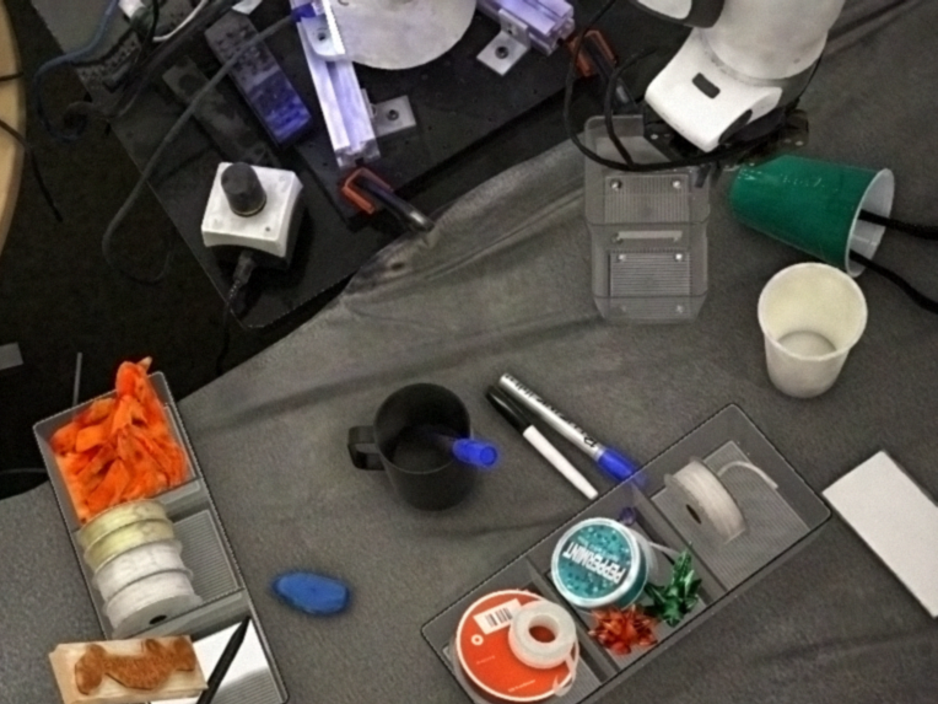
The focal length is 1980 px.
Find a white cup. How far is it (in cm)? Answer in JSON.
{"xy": [806, 349], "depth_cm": 173.0}
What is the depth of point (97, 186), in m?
2.790
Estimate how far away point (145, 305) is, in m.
2.701
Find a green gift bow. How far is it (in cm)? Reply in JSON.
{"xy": [680, 600], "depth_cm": 163.3}
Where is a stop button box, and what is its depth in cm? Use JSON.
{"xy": [249, 214], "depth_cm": 181.4}
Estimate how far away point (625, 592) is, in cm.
161.6
